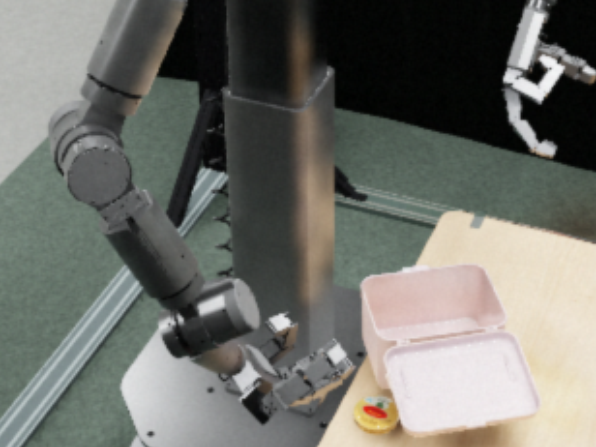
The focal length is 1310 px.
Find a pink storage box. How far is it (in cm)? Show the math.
Location: (428, 357)
Edge pixels: (373, 372), (504, 329)
Size in the image = √((504 - 373)² + (372 - 329)²) = 138 px
Physical size ≈ 22.3 cm
Distance = focal length · physical size / size in the image = 1310 · 22.3 / 138 = 211.7 cm
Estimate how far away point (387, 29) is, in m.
3.598
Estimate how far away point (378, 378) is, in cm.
213.1
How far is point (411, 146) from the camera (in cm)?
368.4
